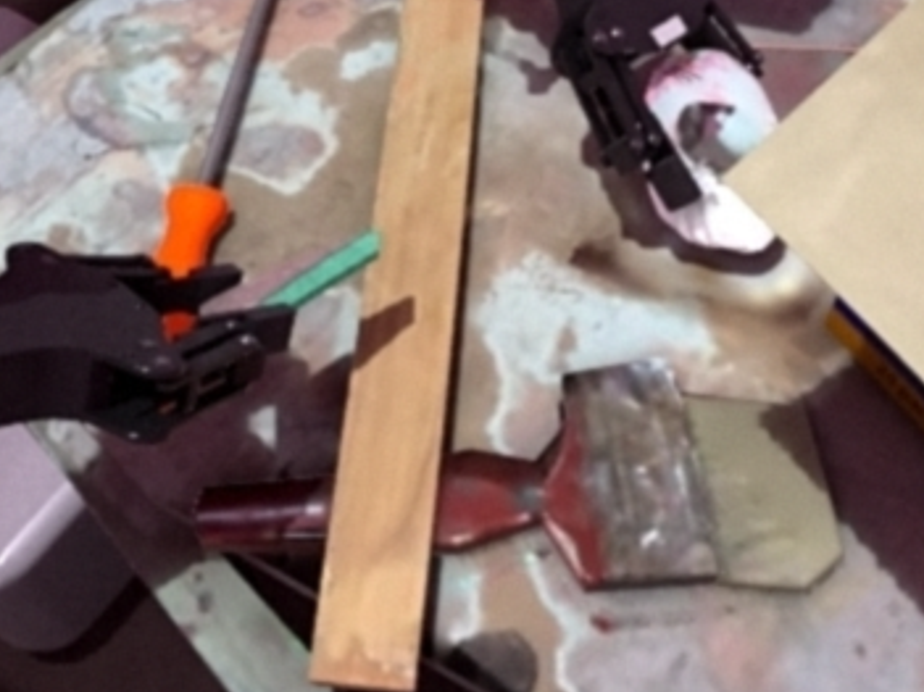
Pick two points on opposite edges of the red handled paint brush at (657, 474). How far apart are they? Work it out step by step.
Physical span ≈ 15.0 cm
Endpoints: (437, 477), (823, 472)
Apparent span = √((823 − 437)² + (477 − 472)²) = 386 px
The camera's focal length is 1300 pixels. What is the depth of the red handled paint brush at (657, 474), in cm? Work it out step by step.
Depth = focal length × physical span ÷ apparent span = 1300 × 15.0 ÷ 386 = 50.5 cm
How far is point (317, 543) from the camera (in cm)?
48.1
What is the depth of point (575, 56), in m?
0.483
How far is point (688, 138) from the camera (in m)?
0.483
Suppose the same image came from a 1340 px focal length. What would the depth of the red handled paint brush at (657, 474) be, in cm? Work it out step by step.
Depth = focal length × physical span ÷ apparent span = 1340 × 15.0 ÷ 386 = 52.1 cm
